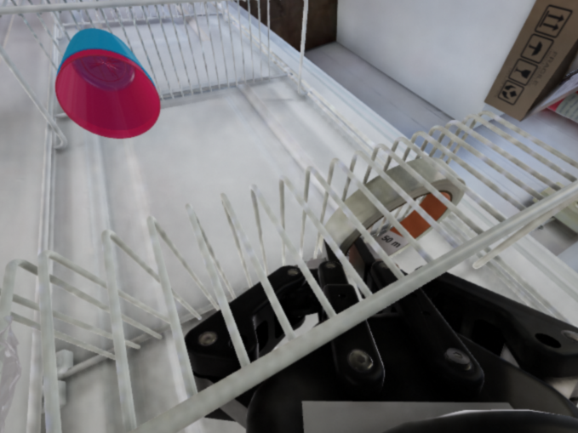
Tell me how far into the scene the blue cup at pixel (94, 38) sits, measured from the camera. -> 9.4 in.
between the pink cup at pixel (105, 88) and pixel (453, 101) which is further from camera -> Pixel (453, 101).
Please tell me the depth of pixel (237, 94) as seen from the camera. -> 15.6 in.
